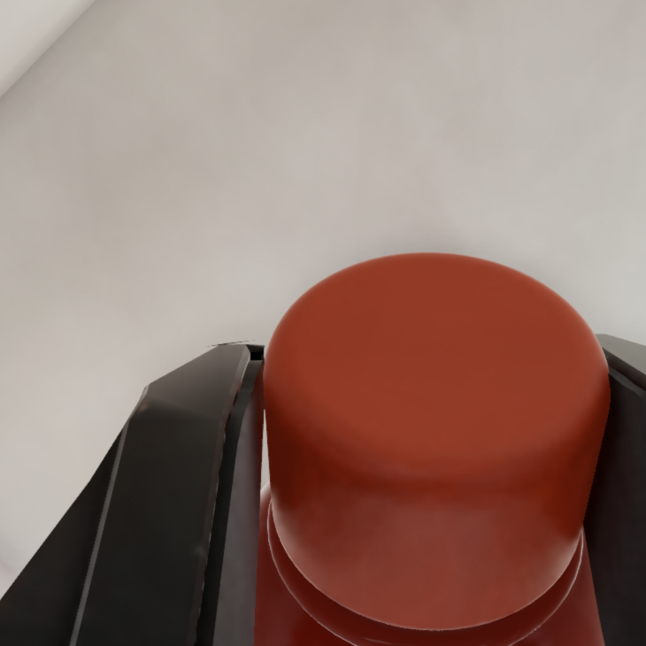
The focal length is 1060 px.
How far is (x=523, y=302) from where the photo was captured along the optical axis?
0.096m

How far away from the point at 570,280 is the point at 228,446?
0.063m

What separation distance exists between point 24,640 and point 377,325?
0.040 metres

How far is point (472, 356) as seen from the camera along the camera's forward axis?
91 mm

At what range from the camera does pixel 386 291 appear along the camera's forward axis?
0.098 m

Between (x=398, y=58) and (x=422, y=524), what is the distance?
0.056 metres

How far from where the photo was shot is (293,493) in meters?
0.092

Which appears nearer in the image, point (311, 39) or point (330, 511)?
point (330, 511)

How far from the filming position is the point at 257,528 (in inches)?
3.87

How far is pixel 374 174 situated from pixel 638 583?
60 millimetres

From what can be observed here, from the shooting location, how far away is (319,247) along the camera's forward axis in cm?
13.4

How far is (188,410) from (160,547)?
16 mm

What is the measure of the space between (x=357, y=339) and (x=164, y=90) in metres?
0.051

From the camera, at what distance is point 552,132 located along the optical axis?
0.383 ft

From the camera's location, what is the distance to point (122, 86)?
12.9 centimetres

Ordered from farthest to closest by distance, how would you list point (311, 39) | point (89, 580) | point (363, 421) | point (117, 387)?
1. point (117, 387)
2. point (311, 39)
3. point (363, 421)
4. point (89, 580)

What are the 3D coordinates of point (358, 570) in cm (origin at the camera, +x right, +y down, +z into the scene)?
(0.3, 2.1, 9.1)

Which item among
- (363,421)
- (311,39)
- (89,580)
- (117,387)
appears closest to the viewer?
(89,580)

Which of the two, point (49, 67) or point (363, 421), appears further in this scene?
point (49, 67)

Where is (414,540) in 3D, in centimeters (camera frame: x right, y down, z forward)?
(0.7, 1.7, 8.6)

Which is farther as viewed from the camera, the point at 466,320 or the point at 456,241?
the point at 456,241

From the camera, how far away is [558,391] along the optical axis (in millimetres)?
88

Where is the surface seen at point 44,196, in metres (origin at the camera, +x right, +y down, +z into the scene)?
(-0.037, -0.017, 0.142)
